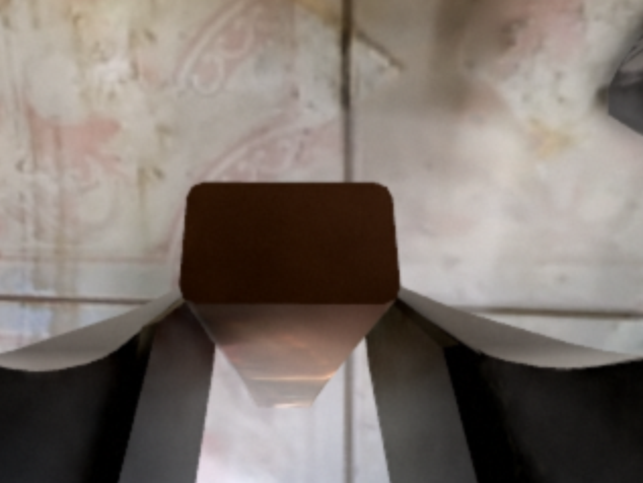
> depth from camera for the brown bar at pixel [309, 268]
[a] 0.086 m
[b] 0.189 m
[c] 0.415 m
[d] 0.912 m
a
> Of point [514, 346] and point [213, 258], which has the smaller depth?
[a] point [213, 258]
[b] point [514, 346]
b
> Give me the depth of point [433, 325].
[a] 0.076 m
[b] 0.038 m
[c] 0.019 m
a
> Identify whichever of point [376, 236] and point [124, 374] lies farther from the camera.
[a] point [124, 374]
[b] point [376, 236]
b
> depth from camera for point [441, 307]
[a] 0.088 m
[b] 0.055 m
a
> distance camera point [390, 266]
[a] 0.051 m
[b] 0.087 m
b
